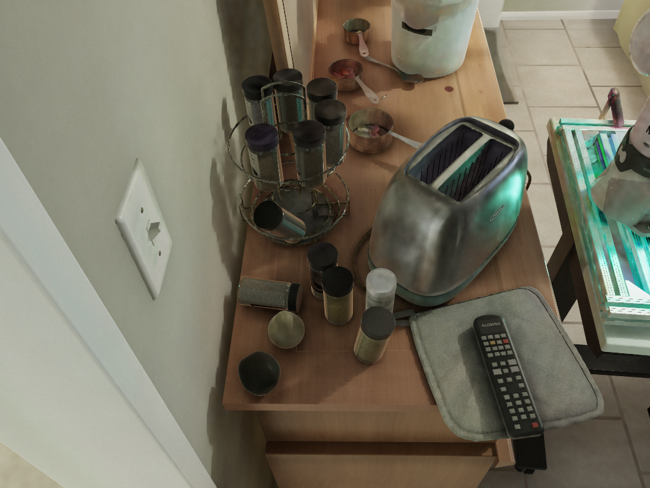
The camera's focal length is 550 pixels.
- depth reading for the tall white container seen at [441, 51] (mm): 1113
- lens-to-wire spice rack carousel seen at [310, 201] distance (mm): 956
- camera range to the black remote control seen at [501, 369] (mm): 729
